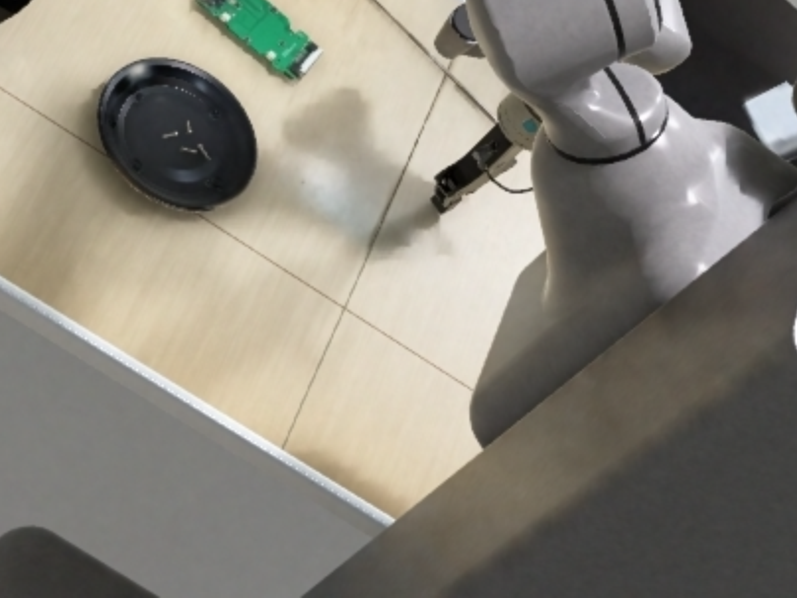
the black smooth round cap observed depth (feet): 7
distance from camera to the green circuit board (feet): 7
